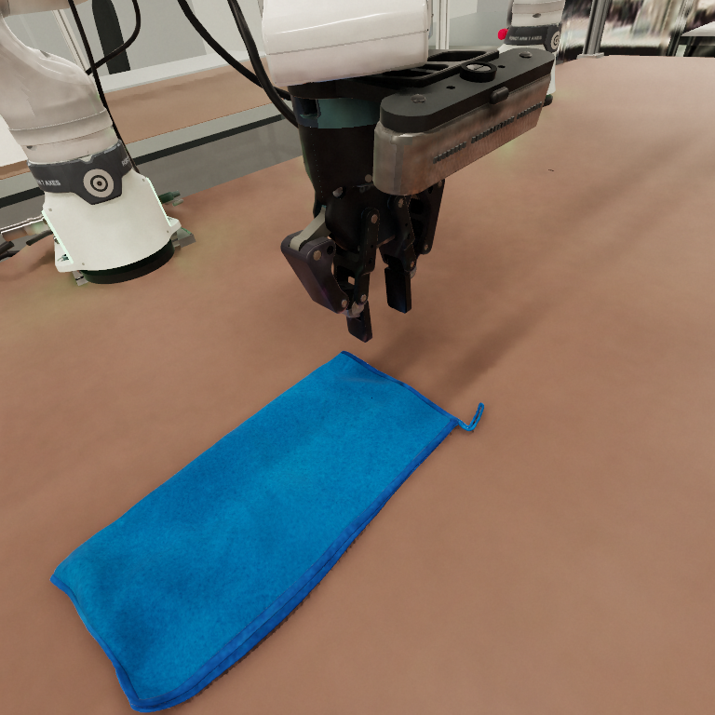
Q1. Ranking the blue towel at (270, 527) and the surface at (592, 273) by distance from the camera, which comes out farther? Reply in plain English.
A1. Looks like the surface at (592, 273).

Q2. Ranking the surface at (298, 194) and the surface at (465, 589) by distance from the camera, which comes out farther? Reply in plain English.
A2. Looks like the surface at (298, 194).

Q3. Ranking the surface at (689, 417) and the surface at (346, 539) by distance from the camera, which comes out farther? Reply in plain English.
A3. Looks like the surface at (689, 417).

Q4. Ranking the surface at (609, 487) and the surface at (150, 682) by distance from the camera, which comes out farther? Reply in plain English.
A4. Looks like the surface at (609, 487).

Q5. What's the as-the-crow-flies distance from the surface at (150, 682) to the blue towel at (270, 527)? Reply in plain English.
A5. Estimated: 0.108 m.

